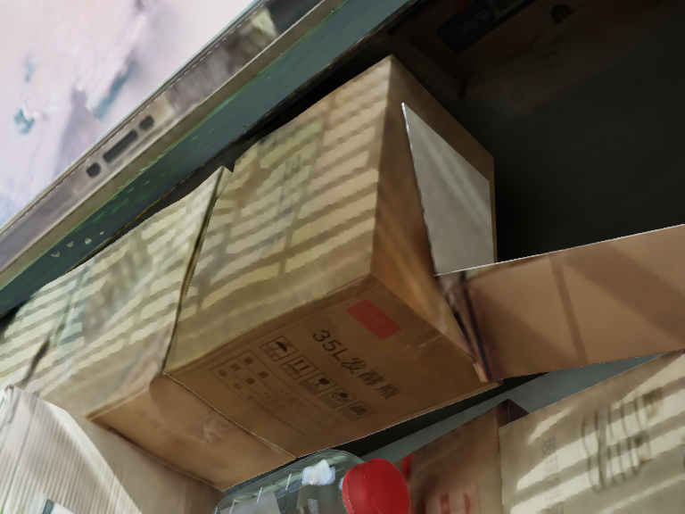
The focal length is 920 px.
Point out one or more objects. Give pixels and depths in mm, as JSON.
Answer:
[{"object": "brown cardboard", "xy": [642, 278], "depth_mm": 1275}]

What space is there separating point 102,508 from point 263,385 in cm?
32.0

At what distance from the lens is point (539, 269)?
132.0 cm

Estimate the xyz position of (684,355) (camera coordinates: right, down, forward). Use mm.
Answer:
(469, 135, 1258)

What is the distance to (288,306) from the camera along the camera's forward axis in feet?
4.364

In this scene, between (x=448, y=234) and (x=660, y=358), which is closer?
(x=660, y=358)

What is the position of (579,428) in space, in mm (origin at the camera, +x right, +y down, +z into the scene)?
(343, 249, 1329)

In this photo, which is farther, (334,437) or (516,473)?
(334,437)

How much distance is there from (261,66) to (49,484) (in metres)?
0.709

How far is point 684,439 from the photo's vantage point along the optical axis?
1178 mm

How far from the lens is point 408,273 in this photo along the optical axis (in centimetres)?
131.5

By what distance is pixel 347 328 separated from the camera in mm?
1327

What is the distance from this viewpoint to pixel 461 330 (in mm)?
1358

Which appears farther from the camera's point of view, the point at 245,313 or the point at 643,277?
the point at 245,313

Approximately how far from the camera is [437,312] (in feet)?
4.357

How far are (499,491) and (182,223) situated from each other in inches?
31.31

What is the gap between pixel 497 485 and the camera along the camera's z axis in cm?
142.4

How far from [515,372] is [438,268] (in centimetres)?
19.2
